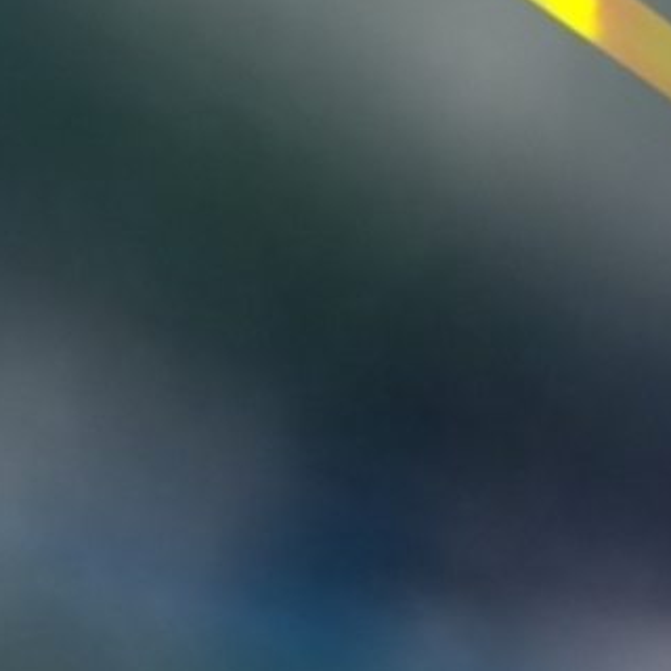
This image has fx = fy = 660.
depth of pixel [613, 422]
Depth: 12.6 centimetres.

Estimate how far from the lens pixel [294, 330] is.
Estimated at 12.6 centimetres.

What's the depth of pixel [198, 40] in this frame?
About 10.6 centimetres.

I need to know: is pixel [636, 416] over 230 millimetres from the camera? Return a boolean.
false

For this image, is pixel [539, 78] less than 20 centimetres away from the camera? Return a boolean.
true

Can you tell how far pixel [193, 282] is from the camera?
It's 12.4 centimetres away.

